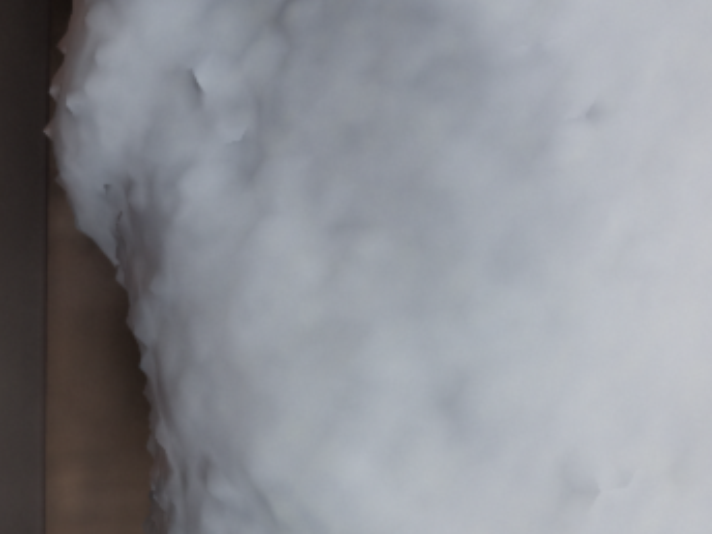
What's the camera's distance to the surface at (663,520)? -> 113 millimeters.
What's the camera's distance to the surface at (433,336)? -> 109 millimeters.
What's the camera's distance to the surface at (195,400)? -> 123 millimeters.
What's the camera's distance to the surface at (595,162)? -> 106 millimeters.
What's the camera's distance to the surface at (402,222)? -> 110 millimeters.
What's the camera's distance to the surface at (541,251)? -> 107 millimeters.
